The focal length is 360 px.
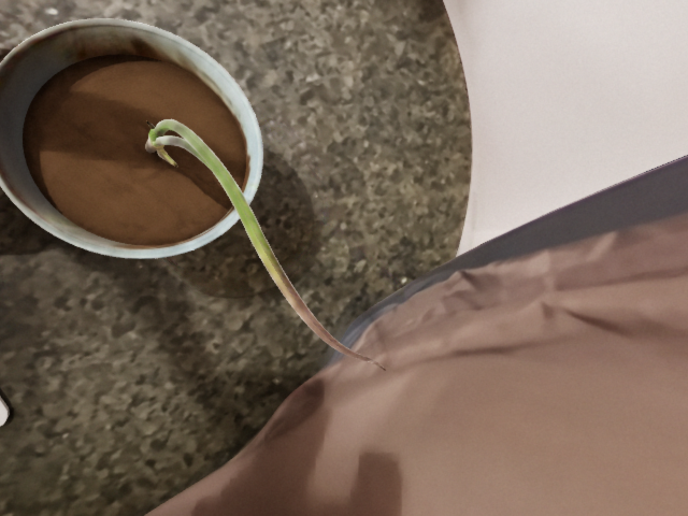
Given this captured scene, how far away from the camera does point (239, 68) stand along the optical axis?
35.3 cm

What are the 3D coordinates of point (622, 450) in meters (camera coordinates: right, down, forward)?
(0.100, 0.069, 0.121)

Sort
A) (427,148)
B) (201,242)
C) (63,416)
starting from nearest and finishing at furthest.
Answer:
(201,242)
(63,416)
(427,148)

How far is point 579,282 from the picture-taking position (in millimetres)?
198

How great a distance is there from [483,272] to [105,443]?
0.347 meters

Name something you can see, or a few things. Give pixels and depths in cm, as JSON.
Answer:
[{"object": "sprout", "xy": [281, 281], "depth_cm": 10.6}]

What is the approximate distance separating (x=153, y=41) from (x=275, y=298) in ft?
0.740

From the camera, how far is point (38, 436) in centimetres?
30.1

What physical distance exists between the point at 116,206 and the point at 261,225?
0.441ft

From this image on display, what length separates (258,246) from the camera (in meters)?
0.104

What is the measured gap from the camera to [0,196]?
0.293 metres

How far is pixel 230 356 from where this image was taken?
0.350 m

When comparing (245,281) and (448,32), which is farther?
(448,32)

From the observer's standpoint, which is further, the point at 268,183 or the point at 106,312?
the point at 268,183

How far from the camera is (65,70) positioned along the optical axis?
234mm

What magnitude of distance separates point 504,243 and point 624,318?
14.3cm

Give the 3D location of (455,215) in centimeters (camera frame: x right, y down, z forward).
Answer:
(14.2, -5.4, 44.4)

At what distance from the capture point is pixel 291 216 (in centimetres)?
37.1
